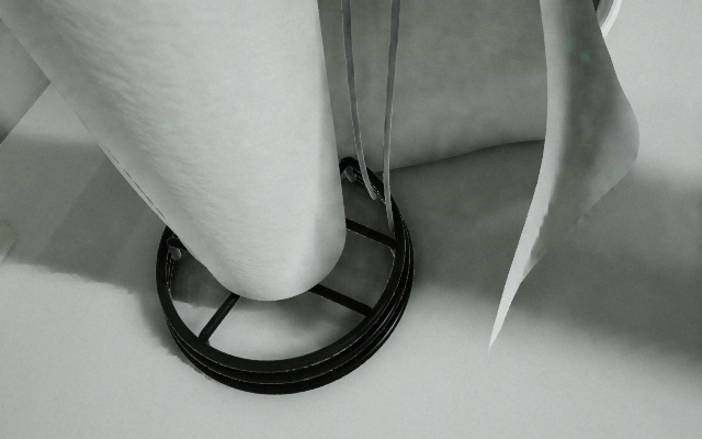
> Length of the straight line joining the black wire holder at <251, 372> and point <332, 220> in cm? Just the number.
10.4
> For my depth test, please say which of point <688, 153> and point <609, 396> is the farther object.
point <688, 153>
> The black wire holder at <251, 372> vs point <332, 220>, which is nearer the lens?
point <332, 220>
